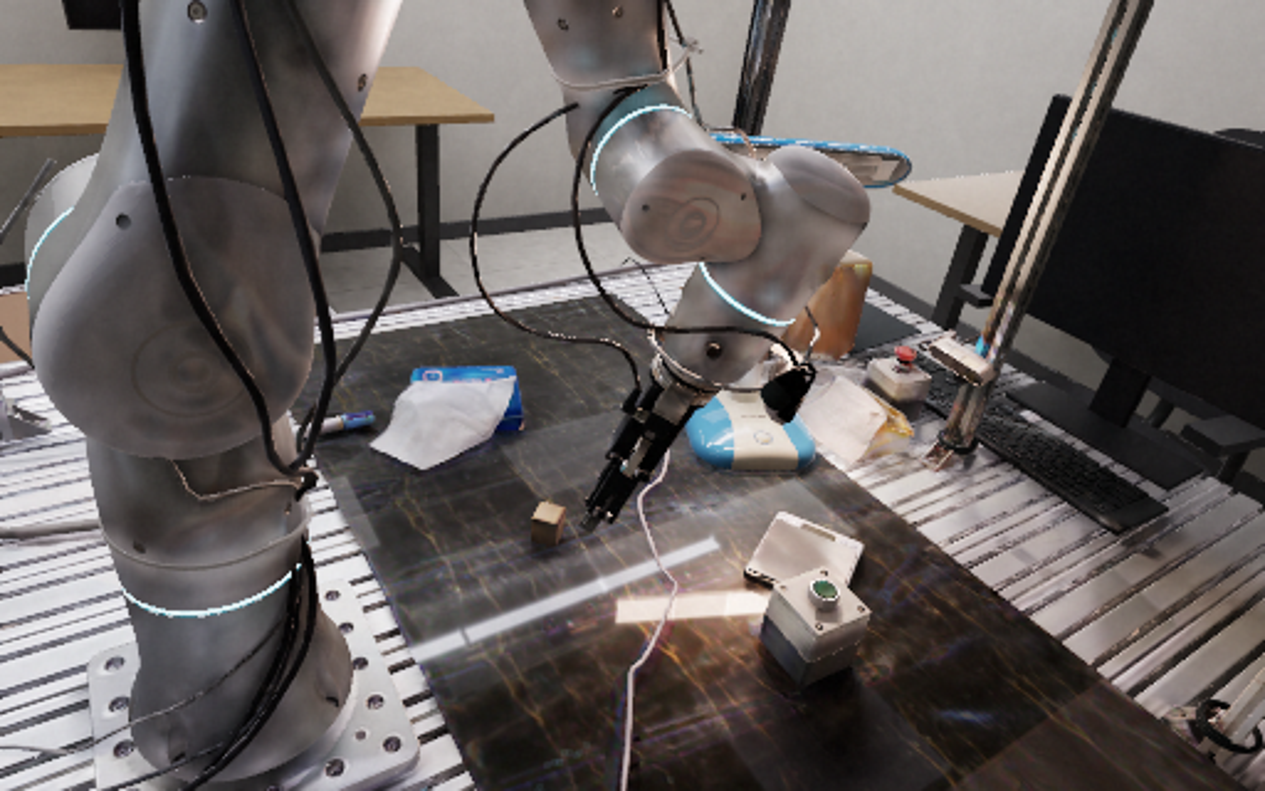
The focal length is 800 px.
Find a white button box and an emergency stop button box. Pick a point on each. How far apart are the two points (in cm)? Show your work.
White button box: pixel (809, 648), depth ≈ 73.3 cm
Emergency stop button box: pixel (905, 376), depth ≈ 116.2 cm
Difference in the image plane ≈ 35.0 cm
Depth difference = 116.2 - 73.3 = 42.9 cm
Distance = √(difference in the image plane² + depth difference²) = √(35.0² + 42.9²) = 55.4 cm
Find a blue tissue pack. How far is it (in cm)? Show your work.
Position in the image: (443, 411)
Edge pixels: (390, 420), (523, 414)
Size in the image = √((523 - 390)² + (420 - 414)²) = 133 px
True size ≈ 16.9 cm
Distance = focal length × true size / size in the image = 800 × 16.9 / 133 = 101.7 cm
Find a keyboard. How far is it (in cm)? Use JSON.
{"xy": [1011, 436], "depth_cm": 115.9}
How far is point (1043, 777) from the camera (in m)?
0.708
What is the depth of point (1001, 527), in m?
1.007
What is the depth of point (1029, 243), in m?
0.957
